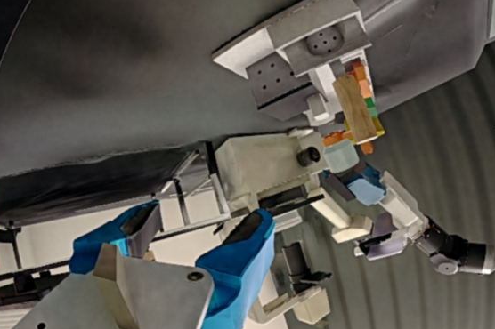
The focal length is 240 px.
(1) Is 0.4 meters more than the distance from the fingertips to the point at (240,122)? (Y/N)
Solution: Y
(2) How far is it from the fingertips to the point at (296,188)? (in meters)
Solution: 0.363 meters
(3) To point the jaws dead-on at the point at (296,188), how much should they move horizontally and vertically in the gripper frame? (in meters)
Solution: right: 0.111 meters / down: 0.073 meters
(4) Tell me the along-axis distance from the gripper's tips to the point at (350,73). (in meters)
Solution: 0.117 meters
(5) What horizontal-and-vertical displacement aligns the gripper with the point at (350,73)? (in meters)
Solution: right: 0.152 meters / up: 0.142 meters
